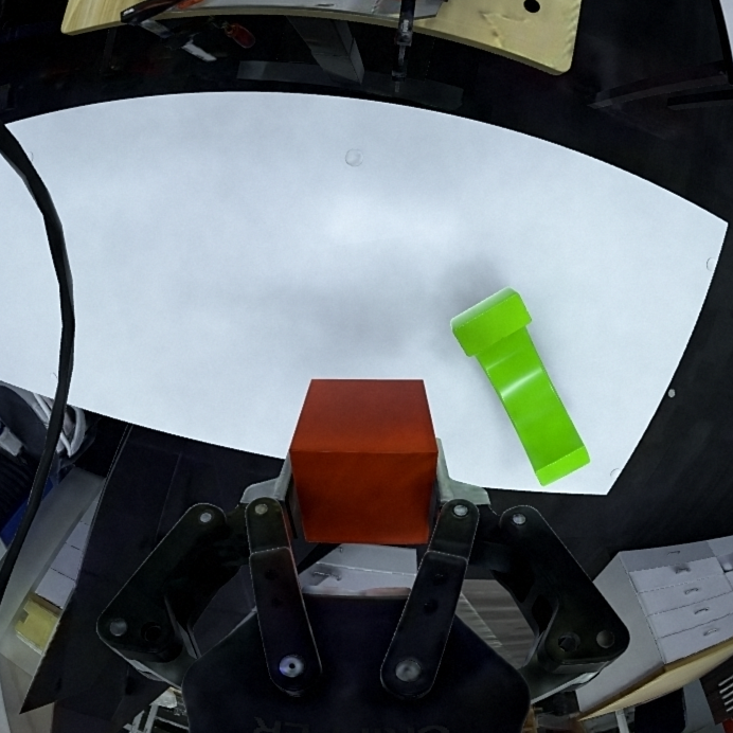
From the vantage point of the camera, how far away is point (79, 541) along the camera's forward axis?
49.33 inches

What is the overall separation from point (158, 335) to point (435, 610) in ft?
0.982

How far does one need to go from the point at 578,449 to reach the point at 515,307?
119mm

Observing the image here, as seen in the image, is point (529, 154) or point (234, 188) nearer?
point (529, 154)

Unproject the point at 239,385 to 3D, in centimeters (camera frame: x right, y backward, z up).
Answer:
(-10.5, -31.0, -1.6)

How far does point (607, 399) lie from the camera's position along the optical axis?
0.293 meters

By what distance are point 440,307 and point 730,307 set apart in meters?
1.684

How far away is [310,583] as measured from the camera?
1389 millimetres

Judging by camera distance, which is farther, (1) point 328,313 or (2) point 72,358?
(1) point 328,313

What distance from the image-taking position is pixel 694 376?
1254 millimetres

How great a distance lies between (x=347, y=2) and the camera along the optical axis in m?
0.280

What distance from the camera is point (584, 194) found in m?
0.219

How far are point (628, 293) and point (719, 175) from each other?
1.400 meters

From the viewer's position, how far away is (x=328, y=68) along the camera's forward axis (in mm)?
690

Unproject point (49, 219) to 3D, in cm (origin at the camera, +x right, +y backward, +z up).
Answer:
(-8.5, -7.4, 3.8)

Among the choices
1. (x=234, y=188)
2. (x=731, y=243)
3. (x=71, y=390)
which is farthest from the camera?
(x=731, y=243)

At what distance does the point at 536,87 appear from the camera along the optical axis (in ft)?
2.816
